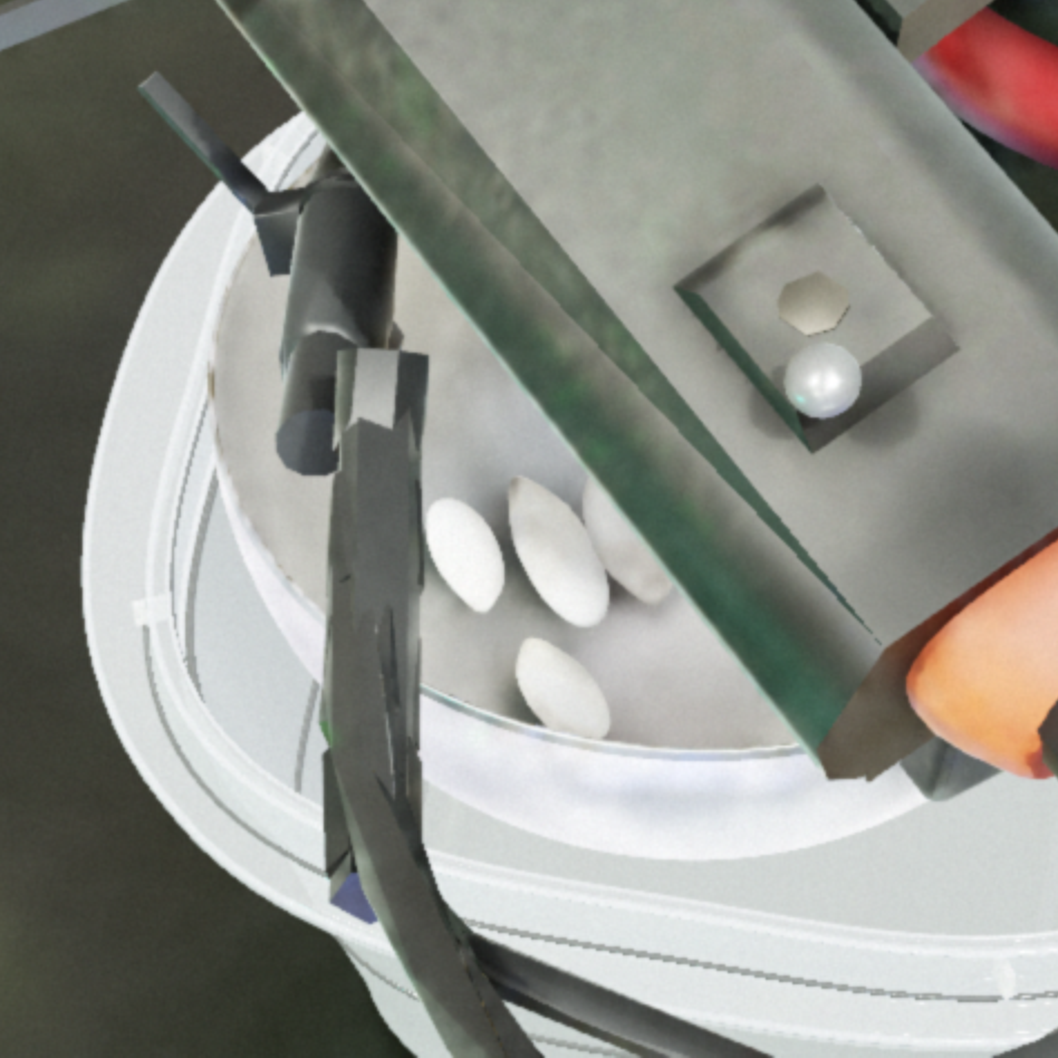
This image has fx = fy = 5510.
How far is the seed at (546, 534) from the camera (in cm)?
75.9
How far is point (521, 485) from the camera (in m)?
0.741
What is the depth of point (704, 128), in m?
0.477
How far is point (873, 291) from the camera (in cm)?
46.2
